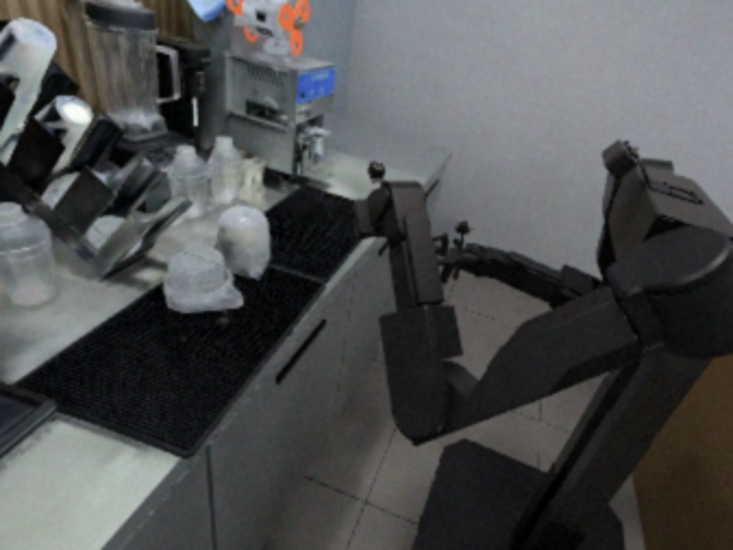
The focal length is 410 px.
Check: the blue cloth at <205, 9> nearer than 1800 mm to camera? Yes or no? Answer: yes
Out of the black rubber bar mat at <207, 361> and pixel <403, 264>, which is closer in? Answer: pixel <403, 264>
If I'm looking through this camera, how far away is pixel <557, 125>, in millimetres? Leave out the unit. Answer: 2189
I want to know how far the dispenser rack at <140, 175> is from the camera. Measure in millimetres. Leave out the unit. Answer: 899
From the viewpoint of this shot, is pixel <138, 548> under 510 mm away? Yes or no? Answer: no
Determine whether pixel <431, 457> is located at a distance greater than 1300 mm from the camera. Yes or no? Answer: yes
